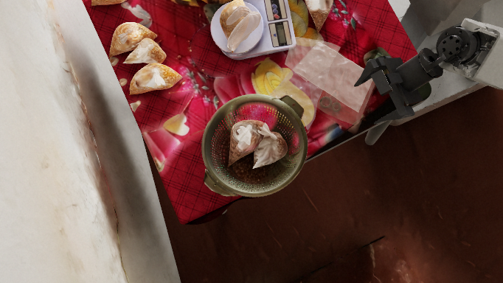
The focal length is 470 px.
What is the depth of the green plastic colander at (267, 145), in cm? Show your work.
Physical size: about 26.2 cm
Edges: (201, 145), (307, 145)
Size in pixels = 307 - 201 = 106 px
Distance from the camera = focal length * physical size / size in pixels = 470 * 26.2 / 106 = 116.2 cm
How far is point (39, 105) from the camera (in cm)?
112.0
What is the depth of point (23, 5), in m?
1.20
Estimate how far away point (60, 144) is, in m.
1.17
